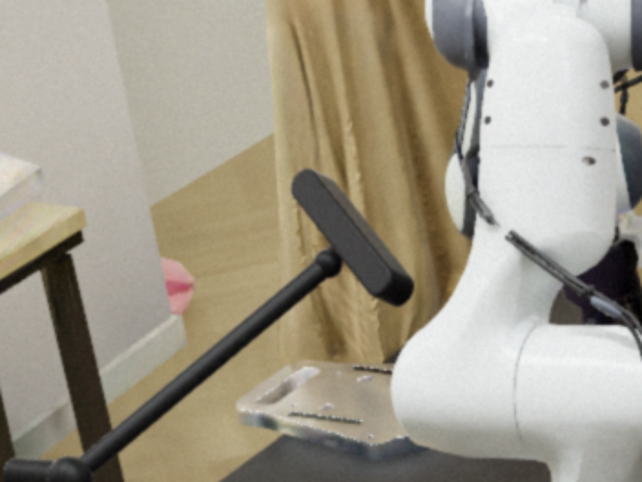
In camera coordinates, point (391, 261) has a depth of 3.6 meters.
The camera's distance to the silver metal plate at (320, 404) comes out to 4.4 meters.
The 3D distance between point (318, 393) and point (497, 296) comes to 1.1 meters.
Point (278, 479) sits 4.2 meters from the camera.
